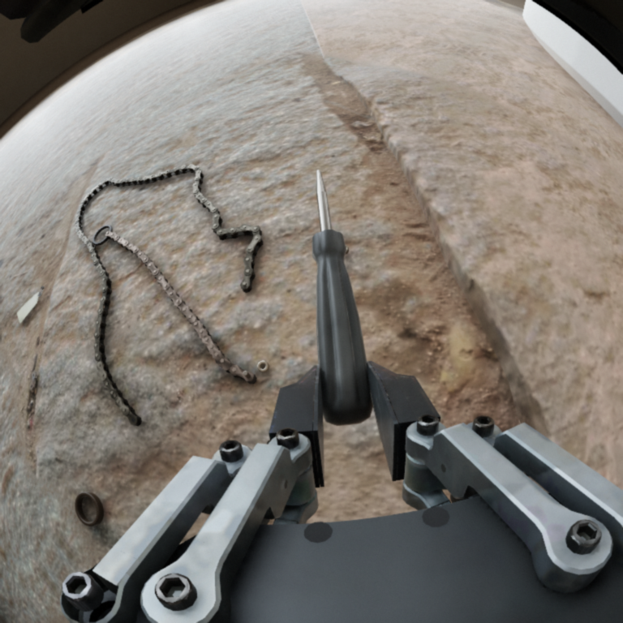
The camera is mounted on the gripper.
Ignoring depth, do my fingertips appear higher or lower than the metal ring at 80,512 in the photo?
higher
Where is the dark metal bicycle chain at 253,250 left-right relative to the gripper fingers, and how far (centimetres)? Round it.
7 to the left
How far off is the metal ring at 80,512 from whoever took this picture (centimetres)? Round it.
20
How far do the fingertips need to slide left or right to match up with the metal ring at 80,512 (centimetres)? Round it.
22 to the left
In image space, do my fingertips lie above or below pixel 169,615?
above
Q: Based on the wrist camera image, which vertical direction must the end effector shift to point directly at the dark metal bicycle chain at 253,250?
up
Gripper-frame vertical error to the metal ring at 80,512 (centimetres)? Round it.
16 down
